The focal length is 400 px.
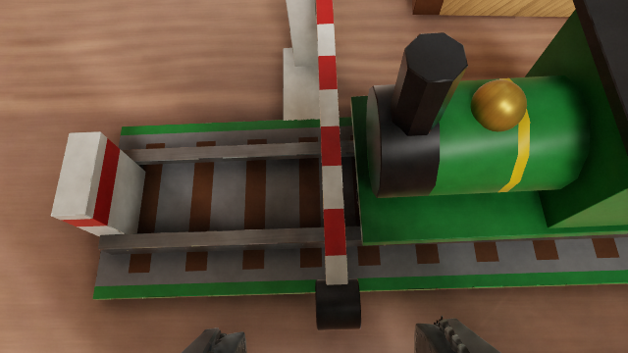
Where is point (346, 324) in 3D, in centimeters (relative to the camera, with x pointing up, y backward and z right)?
(-4.0, -11.0, 0.9)

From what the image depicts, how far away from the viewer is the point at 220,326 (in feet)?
0.540

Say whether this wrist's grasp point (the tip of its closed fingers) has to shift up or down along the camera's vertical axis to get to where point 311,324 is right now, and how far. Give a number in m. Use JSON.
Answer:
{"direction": "down", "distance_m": 0.019}

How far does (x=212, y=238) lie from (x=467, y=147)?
10.2cm

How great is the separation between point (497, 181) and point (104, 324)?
159 millimetres

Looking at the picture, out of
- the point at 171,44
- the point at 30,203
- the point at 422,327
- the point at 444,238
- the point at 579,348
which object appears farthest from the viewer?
the point at 171,44

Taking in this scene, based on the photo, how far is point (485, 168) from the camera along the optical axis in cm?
11.2

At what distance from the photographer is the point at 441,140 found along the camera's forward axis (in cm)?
10.9

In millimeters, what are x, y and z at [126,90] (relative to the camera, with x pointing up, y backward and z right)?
(44, -209, -97)

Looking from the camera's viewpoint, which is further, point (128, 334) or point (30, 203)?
point (30, 203)

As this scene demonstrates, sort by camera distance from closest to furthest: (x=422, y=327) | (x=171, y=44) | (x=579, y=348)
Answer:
(x=422, y=327) → (x=579, y=348) → (x=171, y=44)

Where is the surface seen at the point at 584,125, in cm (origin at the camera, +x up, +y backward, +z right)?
(1.4, -10.8, 7.2)

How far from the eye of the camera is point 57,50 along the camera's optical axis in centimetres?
22.0

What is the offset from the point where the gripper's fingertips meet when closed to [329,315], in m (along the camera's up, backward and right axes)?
(0.003, -0.015, 0.000)

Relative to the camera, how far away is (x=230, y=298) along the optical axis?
168 millimetres

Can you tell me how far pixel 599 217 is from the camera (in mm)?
120

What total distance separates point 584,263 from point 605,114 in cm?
8.7

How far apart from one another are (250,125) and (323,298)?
106 millimetres

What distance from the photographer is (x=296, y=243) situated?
0.161 m

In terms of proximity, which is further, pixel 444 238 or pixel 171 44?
pixel 171 44

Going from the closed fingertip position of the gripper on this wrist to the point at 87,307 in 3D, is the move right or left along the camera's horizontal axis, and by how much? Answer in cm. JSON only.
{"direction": "left", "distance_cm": 9.9}

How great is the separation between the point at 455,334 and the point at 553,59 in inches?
3.58

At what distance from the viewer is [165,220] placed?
0.176m

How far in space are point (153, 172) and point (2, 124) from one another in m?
0.090

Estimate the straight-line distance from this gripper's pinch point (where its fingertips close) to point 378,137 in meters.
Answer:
0.057

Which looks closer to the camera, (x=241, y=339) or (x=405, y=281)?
(x=241, y=339)

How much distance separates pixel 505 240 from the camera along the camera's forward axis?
0.543 ft
